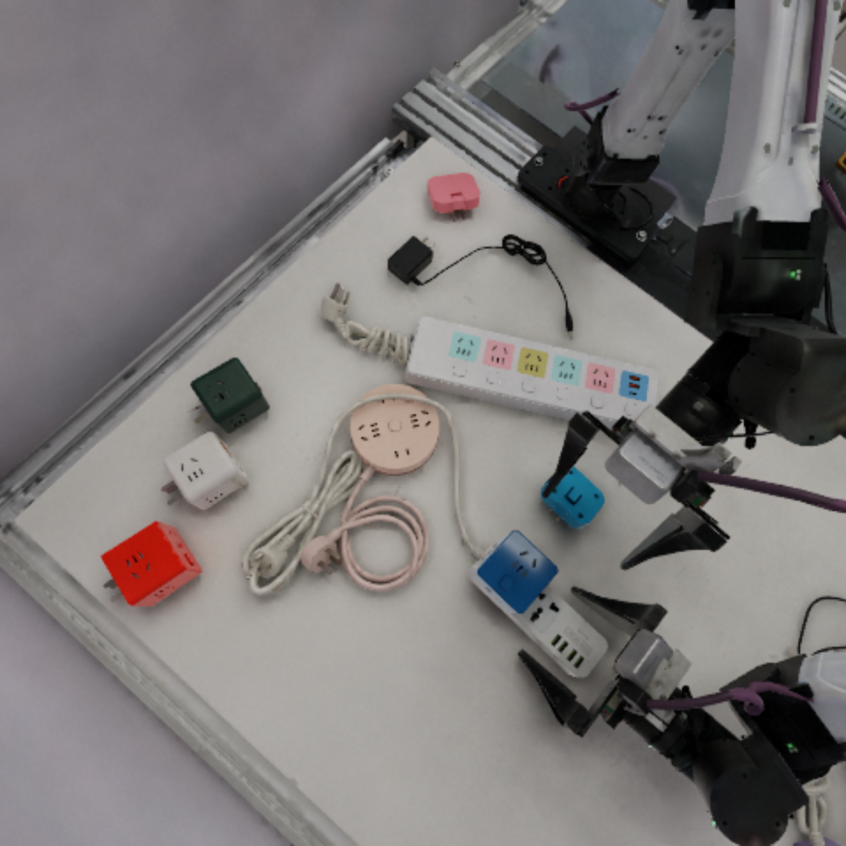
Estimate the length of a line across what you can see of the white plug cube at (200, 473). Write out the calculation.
Actual span ≈ 8.0 cm
Edges: (170, 493), (232, 453)
Apparent span = sqrt((232 - 170)^2 + (493 - 453)^2) = 74 px
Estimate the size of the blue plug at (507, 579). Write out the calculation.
Actual span ≈ 6.8 cm
Edges: (491, 596), (538, 550)
Apparent span = sqrt((538 - 491)^2 + (596 - 550)^2) = 66 px
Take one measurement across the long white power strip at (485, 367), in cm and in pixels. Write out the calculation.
Actual span ≈ 8.2 cm
Edges: (477, 398), (495, 333)
Apparent span = sqrt((495 - 477)^2 + (398 - 333)^2) = 67 px
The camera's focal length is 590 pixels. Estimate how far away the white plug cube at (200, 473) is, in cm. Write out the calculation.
Depth = focal length * actual span / apparent span = 590 * 8.0 / 74 = 63.8 cm
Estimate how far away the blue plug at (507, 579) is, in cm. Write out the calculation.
Depth = focal length * actual span / apparent span = 590 * 6.8 / 66 = 60.8 cm
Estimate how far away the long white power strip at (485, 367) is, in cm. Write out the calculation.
Depth = focal length * actual span / apparent span = 590 * 8.2 / 67 = 72.2 cm
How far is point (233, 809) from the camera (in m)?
0.576
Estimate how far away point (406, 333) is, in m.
0.739
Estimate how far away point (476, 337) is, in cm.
71.3
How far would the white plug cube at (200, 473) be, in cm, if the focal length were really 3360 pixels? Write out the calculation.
Depth = focal length * actual span / apparent span = 3360 * 8.0 / 74 = 363.2 cm
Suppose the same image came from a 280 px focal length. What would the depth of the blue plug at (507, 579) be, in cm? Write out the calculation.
Depth = focal length * actual span / apparent span = 280 * 6.8 / 66 = 28.8 cm
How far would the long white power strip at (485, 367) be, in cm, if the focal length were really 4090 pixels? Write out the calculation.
Depth = focal length * actual span / apparent span = 4090 * 8.2 / 67 = 500.6 cm
